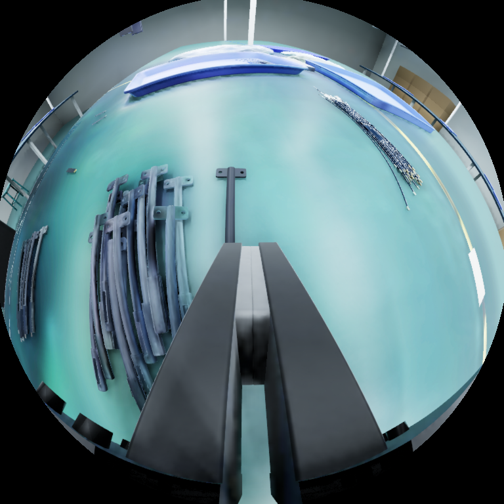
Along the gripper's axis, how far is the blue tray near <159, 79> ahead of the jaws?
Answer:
About 0.167 m.
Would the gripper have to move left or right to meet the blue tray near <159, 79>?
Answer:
Left for the blue tray near <159, 79>.
